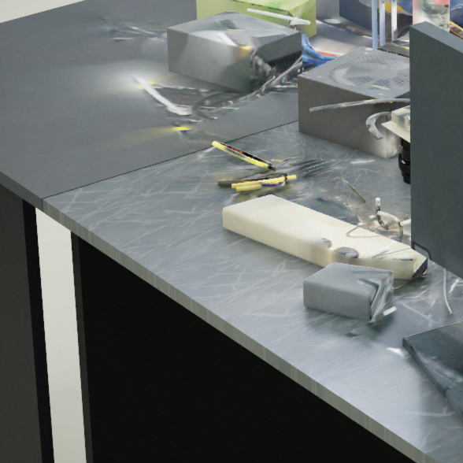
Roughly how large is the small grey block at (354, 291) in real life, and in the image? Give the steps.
Physical size: about 11.5 cm
Edges: (302, 284), (391, 297)
Apparent size = sqrt((391 - 302)^2 + (297 - 284)^2) = 90 px
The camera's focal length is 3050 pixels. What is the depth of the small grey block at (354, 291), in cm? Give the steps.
Depth = focal length * physical size / apparent size = 3050 * 11.5 / 90 = 389.7 cm
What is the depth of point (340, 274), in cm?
382.9
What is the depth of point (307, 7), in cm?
458.7
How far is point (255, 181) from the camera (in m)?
4.128
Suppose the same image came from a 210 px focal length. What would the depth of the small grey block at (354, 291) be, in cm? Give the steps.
Depth = focal length * physical size / apparent size = 210 * 11.5 / 90 = 26.8 cm
